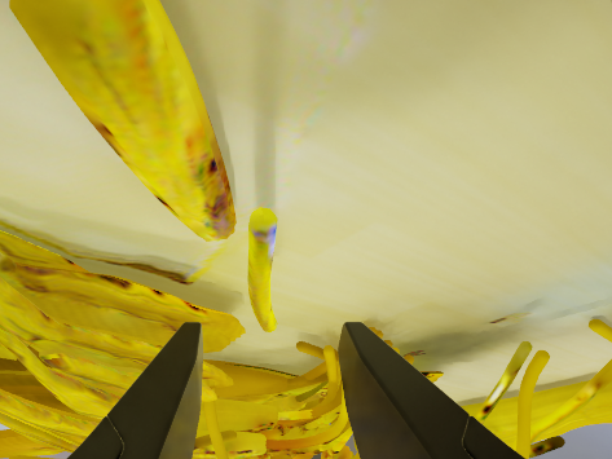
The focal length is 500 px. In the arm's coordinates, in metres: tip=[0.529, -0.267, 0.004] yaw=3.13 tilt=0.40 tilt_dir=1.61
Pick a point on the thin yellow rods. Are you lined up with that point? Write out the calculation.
Thin yellow rods: pixel (603, 327)
Spot straight below the gripper: (267, 253)
Offset right in the picture ≈ 0.197 m
Offset up in the picture ≈ -0.154 m
Picture right, in the arm's axes = (cos(yaw), sin(yaw)) = (cos(3.13), sin(3.13)) = (-1.000, 0.012)
Picture up, in the arm's axes = (-sin(yaw), cos(yaw)) = (-0.012, -1.000)
Move = offset right * picture right + offset up * picture up = 0.197 * (-1.000, 0.012) + (-0.154) * (-0.012, -1.000) = (-0.195, 0.156) m
Goal = tip + move = (0.529, -0.267) + (-0.195, 0.156) = (0.334, -0.111) m
Distance to move = sqrt((-0.195)^2 + 0.156^2) = 0.250 m
Lined up (within 0.02 m)? 0.250 >= 0.02, so no
